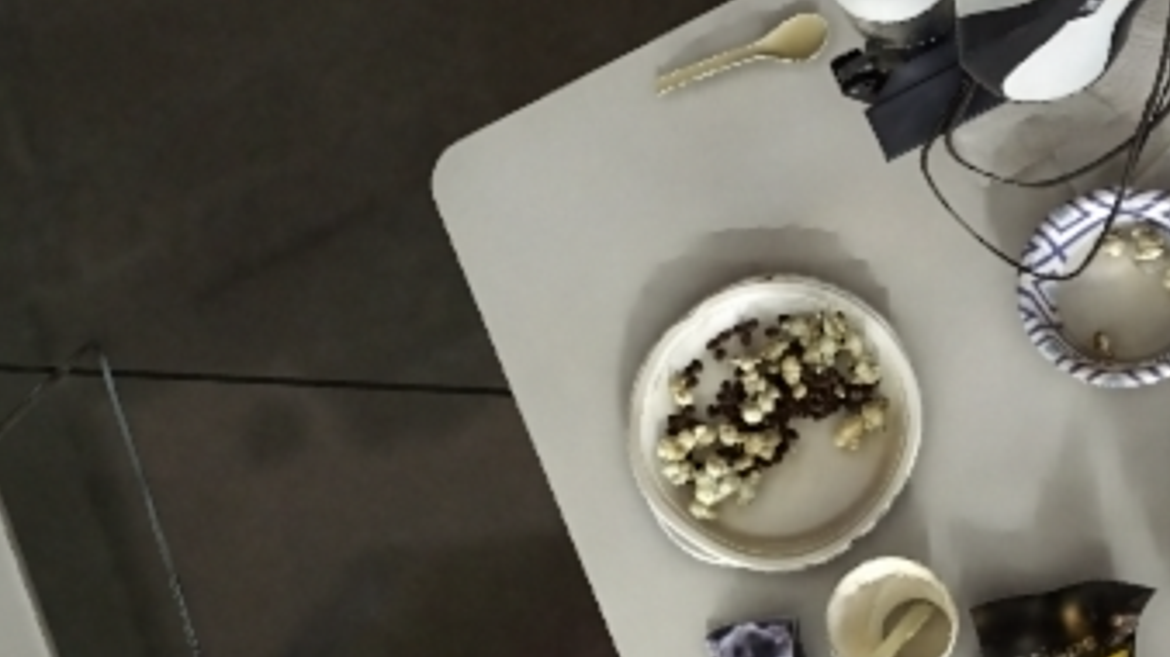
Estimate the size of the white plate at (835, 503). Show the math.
True span ≈ 22.3 cm
Edge pixels: (773, 274), (773, 570)
Span in the image = 570 - 274 = 296 px
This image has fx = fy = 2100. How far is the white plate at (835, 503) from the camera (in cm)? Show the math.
Depth = focal length × true span / span in the image = 2100 × 22.3 / 296 = 158.2 cm
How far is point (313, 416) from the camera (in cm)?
248.5
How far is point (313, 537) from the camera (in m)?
2.461
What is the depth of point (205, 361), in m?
2.529
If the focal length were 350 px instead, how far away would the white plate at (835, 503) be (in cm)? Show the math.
Depth = focal length × true span / span in the image = 350 × 22.3 / 296 = 26.4 cm
